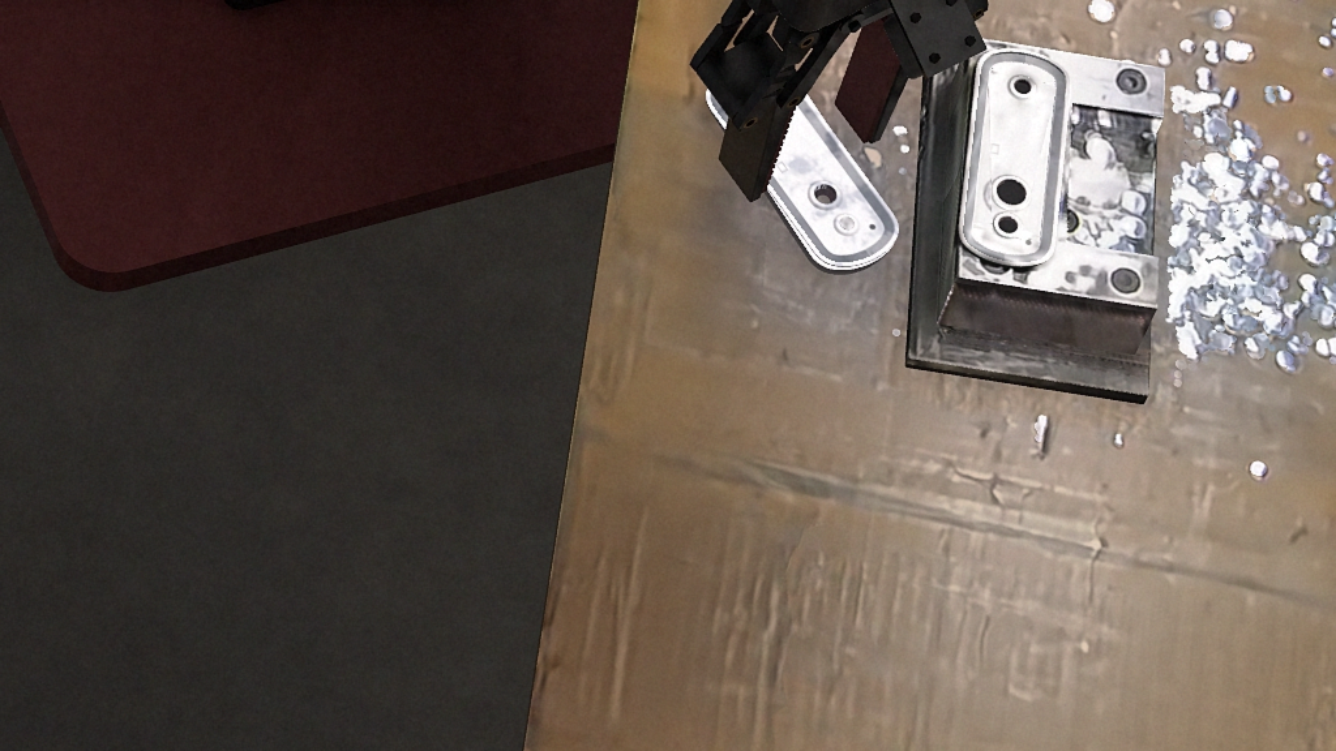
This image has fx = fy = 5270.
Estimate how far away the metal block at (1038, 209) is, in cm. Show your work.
Real size: about 13.3 cm
Endpoints: (1027, 387), (1048, 49)
Size in pixels = sqrt((1048 - 1027)^2 + (387 - 49)^2) = 339 px
Depth = focal length * real size / size in pixels = 5270 * 13.3 / 339 = 206.8 cm
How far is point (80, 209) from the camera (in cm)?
279.1
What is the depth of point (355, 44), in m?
2.874
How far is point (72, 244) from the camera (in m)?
2.779
